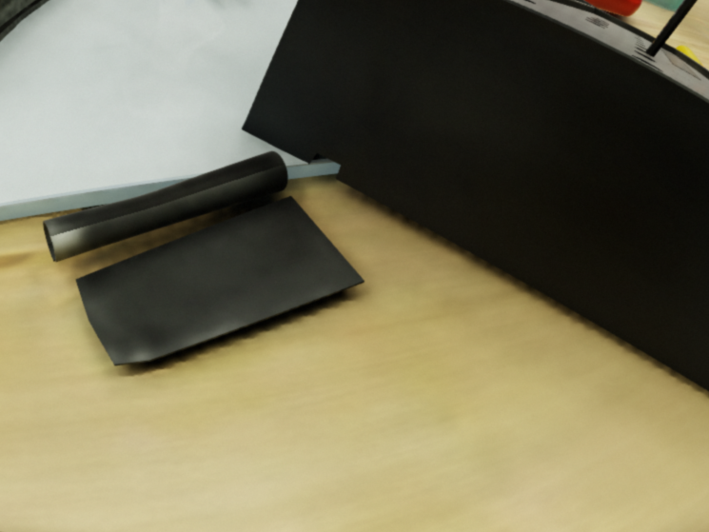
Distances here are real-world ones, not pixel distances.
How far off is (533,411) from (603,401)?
0.016 meters

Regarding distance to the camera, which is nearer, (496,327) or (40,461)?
(40,461)

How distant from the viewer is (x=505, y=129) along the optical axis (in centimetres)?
9.2

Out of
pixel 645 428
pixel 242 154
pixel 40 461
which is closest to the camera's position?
pixel 40 461

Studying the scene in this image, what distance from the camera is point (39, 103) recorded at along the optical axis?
12.2 centimetres

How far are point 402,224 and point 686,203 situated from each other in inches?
2.38

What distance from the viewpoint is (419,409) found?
0.087 metres

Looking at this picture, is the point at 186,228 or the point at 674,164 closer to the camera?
the point at 674,164

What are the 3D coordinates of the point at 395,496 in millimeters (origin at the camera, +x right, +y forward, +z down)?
(6, 75, 35)

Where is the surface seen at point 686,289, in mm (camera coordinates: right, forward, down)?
(63, 88, 5)

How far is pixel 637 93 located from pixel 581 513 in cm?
6.9

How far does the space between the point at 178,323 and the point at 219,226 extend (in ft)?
0.086

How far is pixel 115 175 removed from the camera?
0.350 feet

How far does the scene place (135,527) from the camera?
0.065 m

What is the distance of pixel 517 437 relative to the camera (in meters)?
0.085

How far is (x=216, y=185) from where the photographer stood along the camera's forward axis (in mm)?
102

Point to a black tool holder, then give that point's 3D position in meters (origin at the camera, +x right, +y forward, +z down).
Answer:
[669, 188], at (0.055, 0.081, -0.013)

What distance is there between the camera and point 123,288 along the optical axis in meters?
0.089
